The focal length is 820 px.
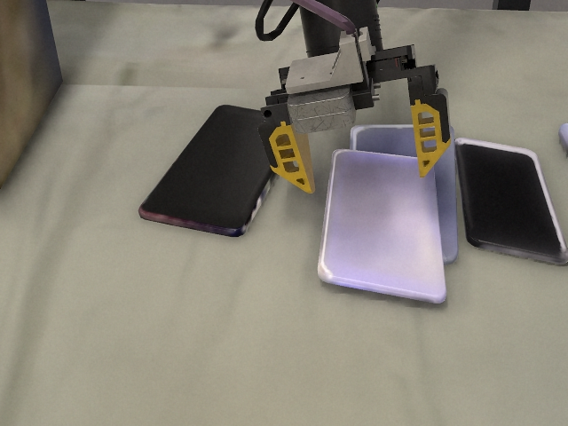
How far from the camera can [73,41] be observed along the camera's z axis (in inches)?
35.53

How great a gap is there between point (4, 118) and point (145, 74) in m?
0.178

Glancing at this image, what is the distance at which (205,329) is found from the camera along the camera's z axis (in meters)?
0.590

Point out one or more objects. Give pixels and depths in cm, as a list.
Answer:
- black phone [490,177]: 69.7 cm
- pale lavender phone [376,244]: 62.7 cm

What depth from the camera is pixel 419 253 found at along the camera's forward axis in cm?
61.9

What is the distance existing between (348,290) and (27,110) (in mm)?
355

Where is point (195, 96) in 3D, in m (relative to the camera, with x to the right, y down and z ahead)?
(-0.088, -0.117, 0.819)

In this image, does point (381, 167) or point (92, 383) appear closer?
point (92, 383)

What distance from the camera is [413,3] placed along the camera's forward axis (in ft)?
6.184

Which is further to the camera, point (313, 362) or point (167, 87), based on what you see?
point (167, 87)

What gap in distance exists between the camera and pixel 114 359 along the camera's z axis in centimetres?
56.9

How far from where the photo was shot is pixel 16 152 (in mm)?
743

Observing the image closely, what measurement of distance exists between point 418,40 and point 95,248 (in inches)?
17.06

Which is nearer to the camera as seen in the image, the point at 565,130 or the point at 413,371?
the point at 413,371

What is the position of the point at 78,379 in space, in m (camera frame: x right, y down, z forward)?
(-0.140, 0.113, 0.557)

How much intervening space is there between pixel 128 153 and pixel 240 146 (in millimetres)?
105

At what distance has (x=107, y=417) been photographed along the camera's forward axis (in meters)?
0.535

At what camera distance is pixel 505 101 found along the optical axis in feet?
2.621
